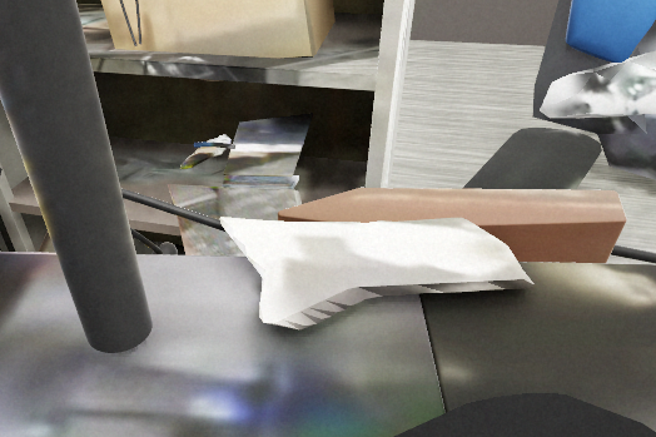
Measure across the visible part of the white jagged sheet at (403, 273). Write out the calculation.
Real size ~ 12.1 cm
Edge pixels: (259, 273), (525, 273)
Apparent size = 525 - 259 = 266 px
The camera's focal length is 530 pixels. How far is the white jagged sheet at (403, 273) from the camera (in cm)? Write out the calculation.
Distance from the camera = focal length * real size / apparent size = 530 * 12.1 / 266 = 24.1 cm
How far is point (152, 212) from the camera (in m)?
1.288
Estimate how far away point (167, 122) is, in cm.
156.1
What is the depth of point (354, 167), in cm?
143.5
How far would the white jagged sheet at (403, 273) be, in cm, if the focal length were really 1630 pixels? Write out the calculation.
Distance from the camera = focal length * real size / apparent size = 1630 * 12.1 / 266 = 74.1 cm
